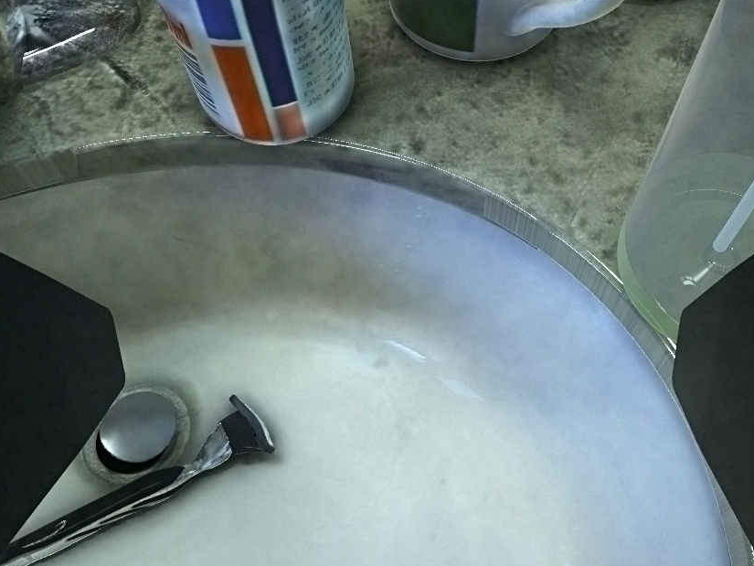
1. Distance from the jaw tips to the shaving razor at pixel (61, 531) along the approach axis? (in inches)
7 in
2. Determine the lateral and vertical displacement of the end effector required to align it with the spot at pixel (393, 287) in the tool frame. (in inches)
1 in left; 5 in down
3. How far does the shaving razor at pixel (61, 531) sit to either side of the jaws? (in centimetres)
17 cm left
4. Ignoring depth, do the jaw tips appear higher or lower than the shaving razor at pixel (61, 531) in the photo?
higher
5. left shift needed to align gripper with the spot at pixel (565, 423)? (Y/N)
N
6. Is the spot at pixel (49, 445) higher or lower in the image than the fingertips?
lower
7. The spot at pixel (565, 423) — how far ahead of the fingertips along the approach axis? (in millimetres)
186 mm
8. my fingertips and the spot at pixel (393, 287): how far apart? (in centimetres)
28 cm
